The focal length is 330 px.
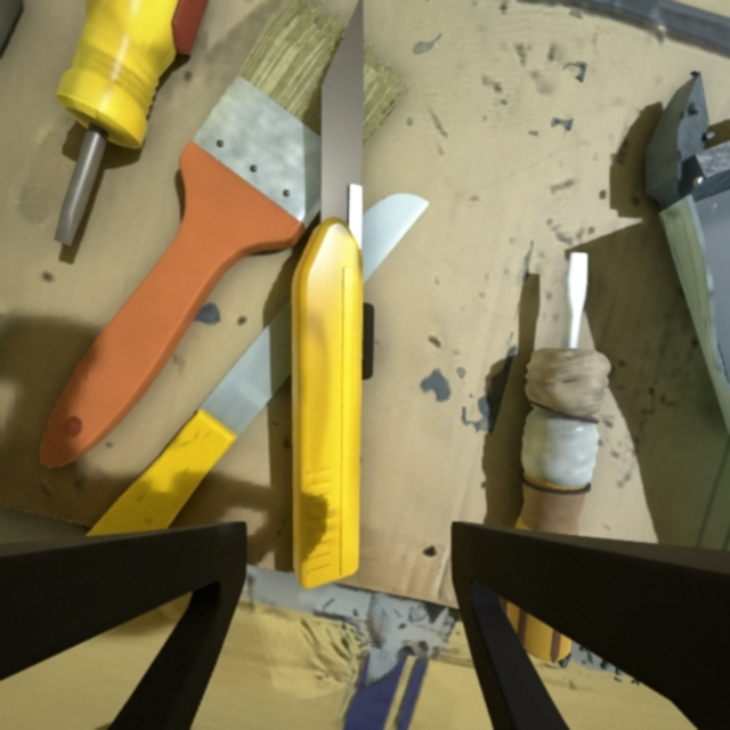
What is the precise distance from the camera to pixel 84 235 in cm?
14.1

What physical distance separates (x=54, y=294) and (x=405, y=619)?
0.721 feet

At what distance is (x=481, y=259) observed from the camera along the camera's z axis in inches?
5.72

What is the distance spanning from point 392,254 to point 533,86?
95mm

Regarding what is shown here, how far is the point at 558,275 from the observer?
0.147m

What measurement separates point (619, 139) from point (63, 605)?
8.63 inches

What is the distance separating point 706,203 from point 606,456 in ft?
0.388

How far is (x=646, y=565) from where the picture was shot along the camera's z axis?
0.027m

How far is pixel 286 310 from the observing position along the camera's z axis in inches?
5.50

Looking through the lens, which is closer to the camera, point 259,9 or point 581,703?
point 259,9

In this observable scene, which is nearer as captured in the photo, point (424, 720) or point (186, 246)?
point (186, 246)

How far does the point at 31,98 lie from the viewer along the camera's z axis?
0.138 metres

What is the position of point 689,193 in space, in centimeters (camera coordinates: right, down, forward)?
(13.0, -6.9, 13.2)

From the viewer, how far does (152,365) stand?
0.440ft

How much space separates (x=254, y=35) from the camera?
13.9cm

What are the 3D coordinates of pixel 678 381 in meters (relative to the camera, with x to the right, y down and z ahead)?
(0.143, 0.008, 0.150)

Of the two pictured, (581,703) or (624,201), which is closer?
(624,201)
